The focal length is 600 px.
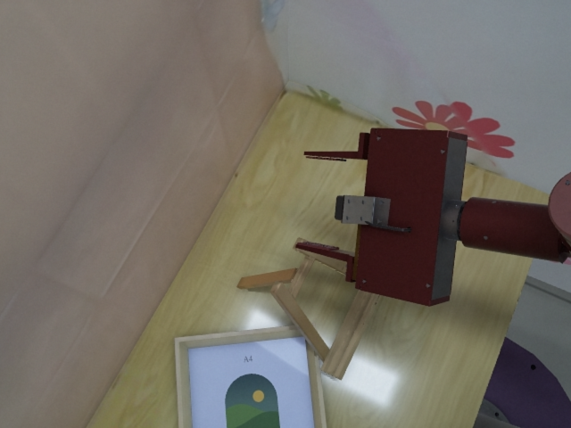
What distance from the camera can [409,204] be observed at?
1.845 ft

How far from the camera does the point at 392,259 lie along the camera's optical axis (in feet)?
1.88

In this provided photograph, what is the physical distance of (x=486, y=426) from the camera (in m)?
1.07

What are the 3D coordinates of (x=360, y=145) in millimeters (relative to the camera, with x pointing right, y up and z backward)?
(75, 68, -599)

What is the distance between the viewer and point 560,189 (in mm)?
417

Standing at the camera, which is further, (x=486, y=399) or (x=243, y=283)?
(x=486, y=399)

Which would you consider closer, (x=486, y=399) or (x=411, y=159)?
(x=411, y=159)

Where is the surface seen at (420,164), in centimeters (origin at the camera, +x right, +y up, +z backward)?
(12.5, 4.6, -55.4)

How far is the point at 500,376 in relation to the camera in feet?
4.53

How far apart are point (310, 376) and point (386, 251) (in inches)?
17.96

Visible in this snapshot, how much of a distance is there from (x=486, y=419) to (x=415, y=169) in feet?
2.53

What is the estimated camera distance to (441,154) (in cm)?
54.1

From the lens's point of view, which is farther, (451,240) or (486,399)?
(486,399)

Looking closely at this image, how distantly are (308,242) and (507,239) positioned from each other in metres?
0.23

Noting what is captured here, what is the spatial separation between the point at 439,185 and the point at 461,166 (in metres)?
0.04

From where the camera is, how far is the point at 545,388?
53.98 inches

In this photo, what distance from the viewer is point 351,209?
0.57 m
